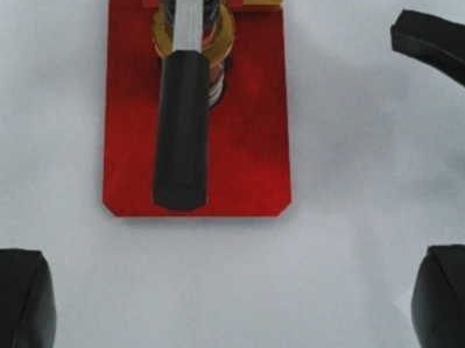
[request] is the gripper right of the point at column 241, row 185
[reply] no
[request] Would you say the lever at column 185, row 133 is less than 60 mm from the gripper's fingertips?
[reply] no
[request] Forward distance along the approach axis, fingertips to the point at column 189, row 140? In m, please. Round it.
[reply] Something like 0.07 m.
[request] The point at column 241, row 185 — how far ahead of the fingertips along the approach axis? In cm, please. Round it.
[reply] Looks like 23 cm.
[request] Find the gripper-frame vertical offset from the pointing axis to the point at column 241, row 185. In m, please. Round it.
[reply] It's 0.14 m down.
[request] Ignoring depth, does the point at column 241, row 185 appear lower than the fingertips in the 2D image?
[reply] No.
